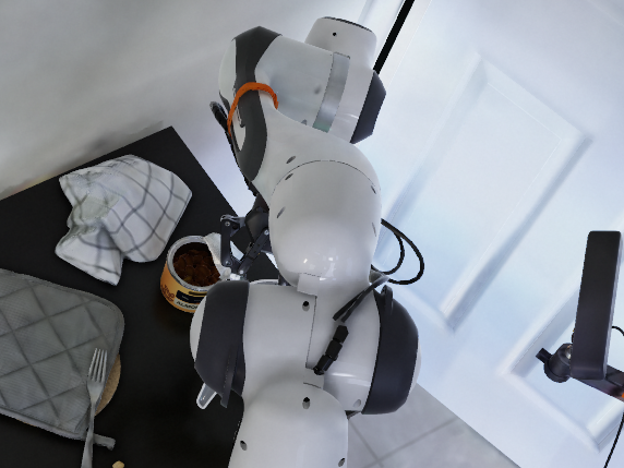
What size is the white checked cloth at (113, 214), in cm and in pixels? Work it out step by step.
Actual span ≈ 16.3 cm
Endpoints: (62, 189), (167, 242)
Span in the image = √((167 − 62)² + (242 − 189)²) = 118 px
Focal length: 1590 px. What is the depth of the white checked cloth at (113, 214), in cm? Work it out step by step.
Depth = focal length × actual span / span in the image = 1590 × 16.3 / 118 = 219.6 cm
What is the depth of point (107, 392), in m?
2.060
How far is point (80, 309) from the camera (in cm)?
209.8
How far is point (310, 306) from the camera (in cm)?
147.7
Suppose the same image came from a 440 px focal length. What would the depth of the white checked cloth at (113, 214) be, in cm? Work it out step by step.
Depth = focal length × actual span / span in the image = 440 × 16.3 / 118 = 60.8 cm
